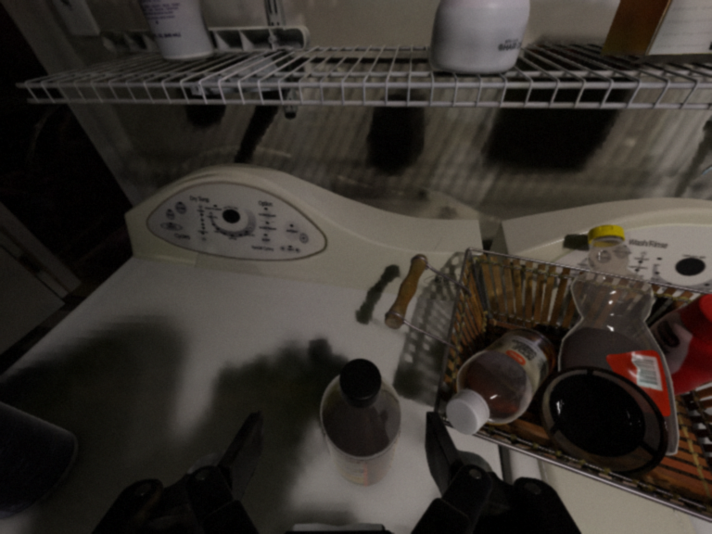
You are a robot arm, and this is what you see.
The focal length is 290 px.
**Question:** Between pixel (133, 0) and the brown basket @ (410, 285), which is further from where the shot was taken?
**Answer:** Pixel (133, 0).

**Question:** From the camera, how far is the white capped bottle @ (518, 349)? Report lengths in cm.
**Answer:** Approx. 30.9 centimeters.

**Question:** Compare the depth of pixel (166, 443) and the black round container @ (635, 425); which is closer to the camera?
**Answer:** The black round container @ (635, 425).

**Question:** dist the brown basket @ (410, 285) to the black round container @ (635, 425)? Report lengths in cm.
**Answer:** Approx. 24.9 centimeters.

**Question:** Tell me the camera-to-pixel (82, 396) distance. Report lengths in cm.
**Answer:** Approx. 38.7 centimeters.

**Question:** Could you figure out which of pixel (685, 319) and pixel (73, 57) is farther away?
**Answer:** Pixel (73, 57).

